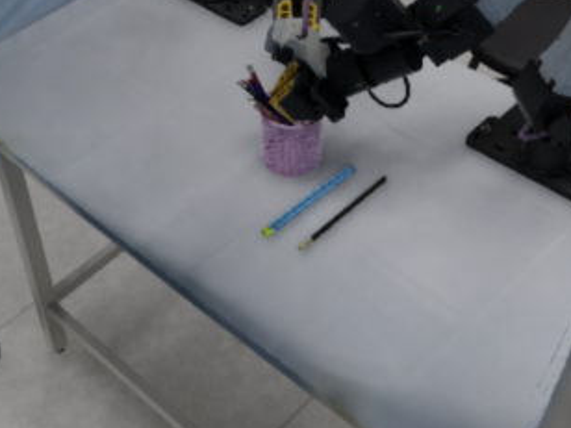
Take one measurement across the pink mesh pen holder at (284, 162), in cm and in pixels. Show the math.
Real size ≈ 7.8 cm
Opposite edges: (261, 144), (320, 148)
Size in pixels = √((320 − 261)² + (148 − 144)²) = 59 px
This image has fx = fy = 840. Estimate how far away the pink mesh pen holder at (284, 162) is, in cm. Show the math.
Distance from the camera = focal length × real size ÷ size in pixels = 840 × 7.8 ÷ 59 = 111.1 cm
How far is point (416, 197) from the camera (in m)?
1.091
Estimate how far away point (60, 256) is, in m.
2.009
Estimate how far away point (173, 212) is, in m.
1.098
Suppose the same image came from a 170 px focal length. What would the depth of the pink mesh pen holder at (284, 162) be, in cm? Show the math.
Distance from the camera = focal length × real size ÷ size in pixels = 170 × 7.8 ÷ 59 = 22.5 cm
